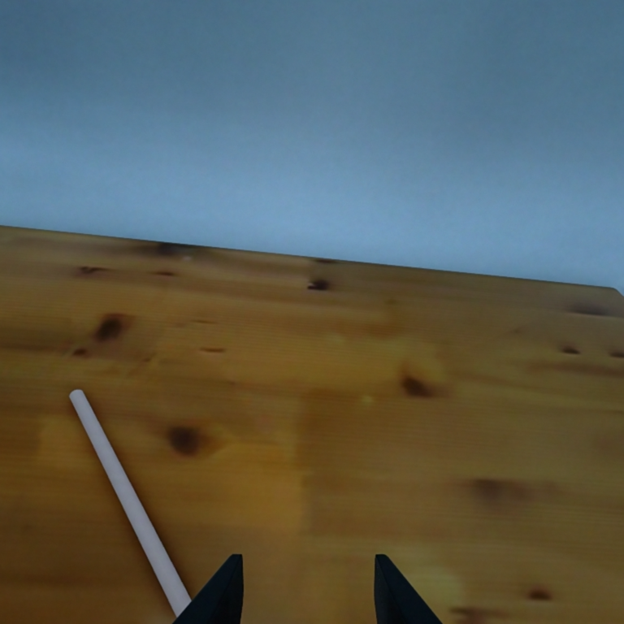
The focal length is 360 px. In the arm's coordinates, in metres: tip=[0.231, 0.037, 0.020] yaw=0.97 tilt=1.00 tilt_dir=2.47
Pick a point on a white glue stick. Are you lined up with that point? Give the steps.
White glue stick: pixel (139, 518)
Spot straight below the gripper: below the image
Gap right in the image: about -0.074 m
Gap up in the image: about 0.038 m
Image right, in the arm's axes = (cos(yaw), sin(yaw)) = (cos(0.97), sin(0.97)) = (0.565, 0.825)
Image up, in the arm's axes = (-sin(yaw), cos(yaw)) = (-0.825, 0.565)
Move = gap right * image right + gap up * image up = -0.074 * (0.565, 0.825) + 0.038 * (-0.825, 0.565) = (-0.073, -0.040) m
Goal = tip + move = (0.231, 0.037) + (-0.073, -0.040) = (0.158, -0.003) m
Distance to move = sqrt((-0.073)^2 + (-0.040)^2) = 0.083 m
Lined up (within 0.02 m)? 0.083 >= 0.02, so no
